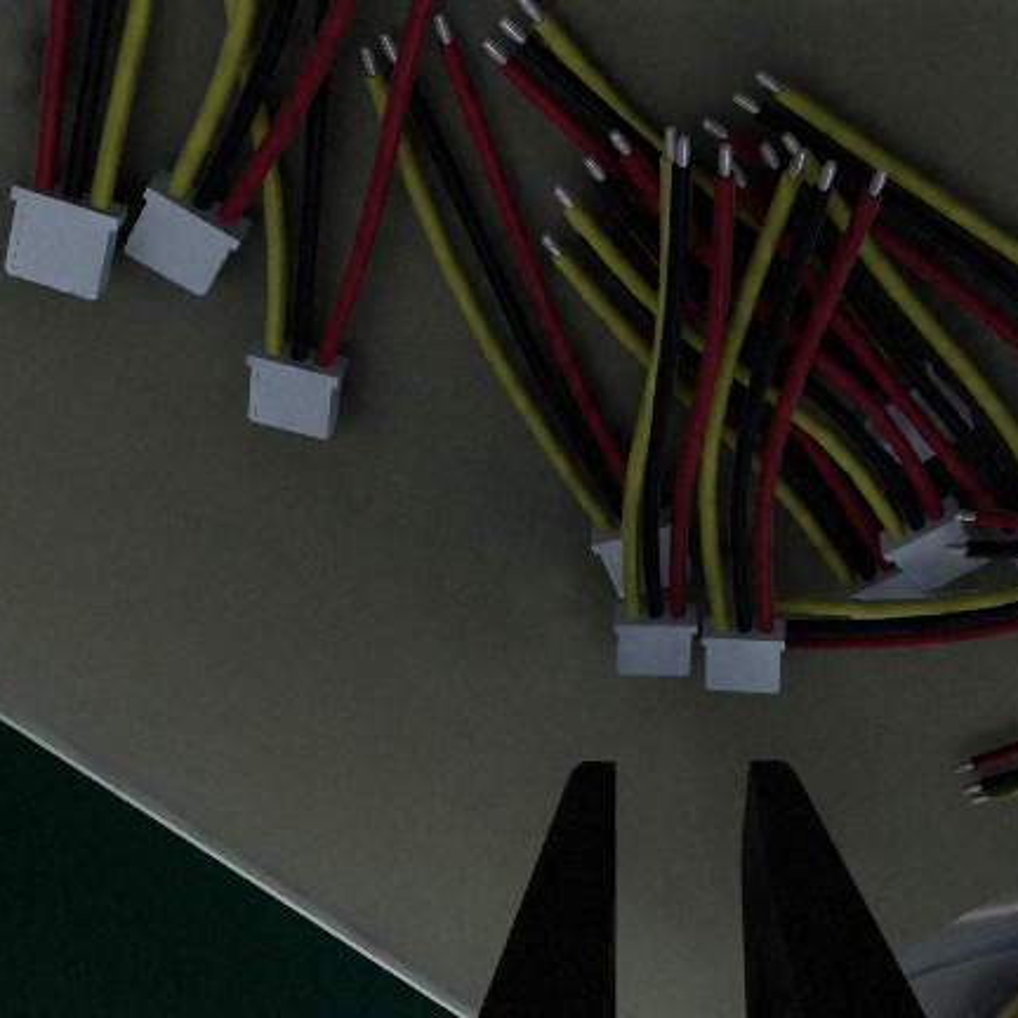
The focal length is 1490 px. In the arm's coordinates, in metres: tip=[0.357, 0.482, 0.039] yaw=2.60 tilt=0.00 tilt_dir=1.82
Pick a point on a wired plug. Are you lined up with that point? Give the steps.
Wired plug: at (646, 649)
Spot straight below the gripper: (675, 668)
Gap right in the picture ≈ -0.003 m
Gap up in the picture ≈ 0.010 m
Picture right, in the arm's axes = (cos(yaw), sin(yaw)) = (cos(2.60), sin(2.60)) = (-0.857, 0.516)
Picture up, in the arm's axes = (-sin(yaw), cos(yaw)) = (-0.516, -0.857)
Move = gap right * picture right + gap up * picture up = -0.003 * (-0.857, 0.516) + 0.010 * (-0.516, -0.857) = (-0.003, -0.010) m
Goal = tip + move = (0.357, 0.482) + (-0.003, -0.010) = (0.354, 0.472) m
Distance to move = sqrt((-0.003)^2 + (-0.010)^2) = 0.010 m
Lined up (within 0.02 m)? 0.010 < 0.02, so yes
